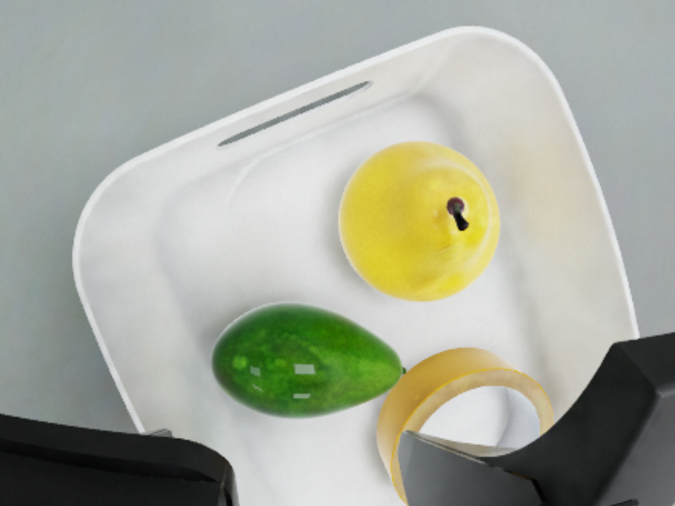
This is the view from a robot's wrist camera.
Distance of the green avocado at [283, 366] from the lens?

20.7 centimeters.

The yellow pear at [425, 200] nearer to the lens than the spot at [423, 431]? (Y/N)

Y.

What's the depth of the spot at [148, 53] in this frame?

23.7 centimeters.

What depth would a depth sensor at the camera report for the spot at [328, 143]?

25.3 centimeters.

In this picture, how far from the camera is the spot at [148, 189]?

19.8 centimeters.

